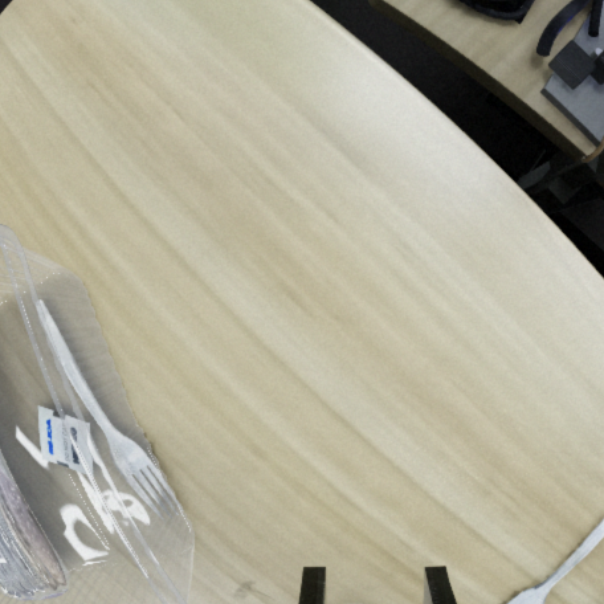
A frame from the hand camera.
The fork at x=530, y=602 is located 206mm from the end effector's fingertips.
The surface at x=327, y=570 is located 151mm from the end effector's fingertips.
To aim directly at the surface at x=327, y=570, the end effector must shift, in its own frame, down.
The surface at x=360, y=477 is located 125mm from the end effector's fingertips.
